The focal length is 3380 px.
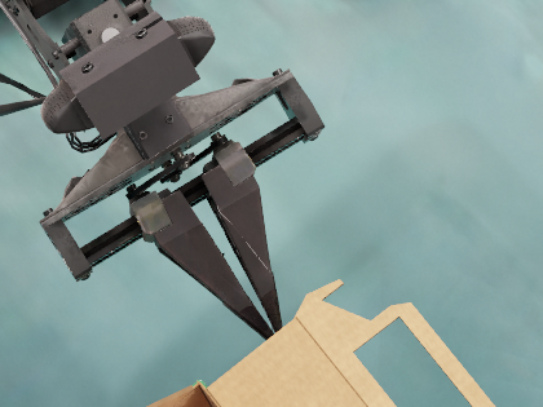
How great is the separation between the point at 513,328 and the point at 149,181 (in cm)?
26.3

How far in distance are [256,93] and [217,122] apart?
26mm

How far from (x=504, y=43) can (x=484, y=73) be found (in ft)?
0.069

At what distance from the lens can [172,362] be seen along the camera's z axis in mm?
1898

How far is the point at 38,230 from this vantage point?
1.922 meters

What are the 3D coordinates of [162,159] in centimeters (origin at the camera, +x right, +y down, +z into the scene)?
(-5.6, -2.3, 174.7)

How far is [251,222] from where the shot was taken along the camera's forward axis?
68.12 inches

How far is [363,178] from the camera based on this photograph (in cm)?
191.3

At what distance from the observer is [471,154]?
1911mm

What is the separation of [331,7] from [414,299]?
177 millimetres

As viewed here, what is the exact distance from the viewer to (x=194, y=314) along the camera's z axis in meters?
1.904

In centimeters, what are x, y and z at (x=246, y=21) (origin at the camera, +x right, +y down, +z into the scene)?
(-1.4, -10.4, 194.0)

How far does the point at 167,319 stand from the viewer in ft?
6.247

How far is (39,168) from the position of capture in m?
1.930

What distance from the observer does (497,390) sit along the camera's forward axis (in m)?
1.880

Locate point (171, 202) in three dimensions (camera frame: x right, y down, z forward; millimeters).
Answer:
(-51, -1, 1724)

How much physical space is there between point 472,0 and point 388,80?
67mm
